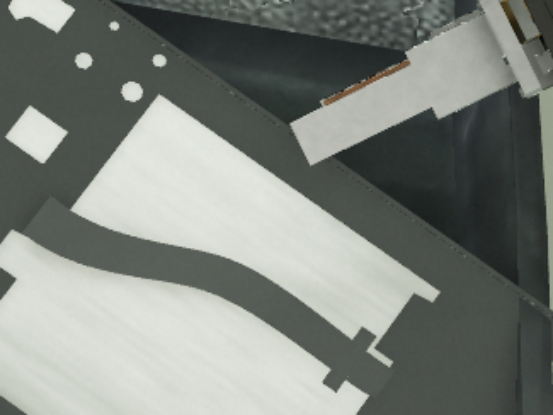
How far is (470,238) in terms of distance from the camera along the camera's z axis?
1.469 metres

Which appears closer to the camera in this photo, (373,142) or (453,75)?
(453,75)

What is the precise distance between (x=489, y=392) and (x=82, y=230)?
0.515 ft

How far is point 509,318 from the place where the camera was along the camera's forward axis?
1406 mm

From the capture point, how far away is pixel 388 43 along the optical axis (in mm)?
1468

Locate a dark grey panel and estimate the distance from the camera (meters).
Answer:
[307,342], 1.392 meters

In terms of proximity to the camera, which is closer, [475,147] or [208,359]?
[208,359]

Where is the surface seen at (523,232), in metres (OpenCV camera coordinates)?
(0.090, 0.009, 1.422)

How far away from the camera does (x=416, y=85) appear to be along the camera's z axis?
1334 mm

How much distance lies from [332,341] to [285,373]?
0.021 metres

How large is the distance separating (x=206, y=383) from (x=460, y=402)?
9.1 cm

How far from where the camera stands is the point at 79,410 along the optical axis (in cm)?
137.5

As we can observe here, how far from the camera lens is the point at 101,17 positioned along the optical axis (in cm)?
142.2

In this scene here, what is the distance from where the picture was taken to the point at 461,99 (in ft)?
4.369

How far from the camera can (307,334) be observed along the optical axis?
54.86 inches

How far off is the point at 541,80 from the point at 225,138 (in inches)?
5.98

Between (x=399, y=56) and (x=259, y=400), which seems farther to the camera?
(x=399, y=56)

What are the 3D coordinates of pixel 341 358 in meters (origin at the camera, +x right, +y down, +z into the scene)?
(0.023, 0.054, 1.392)
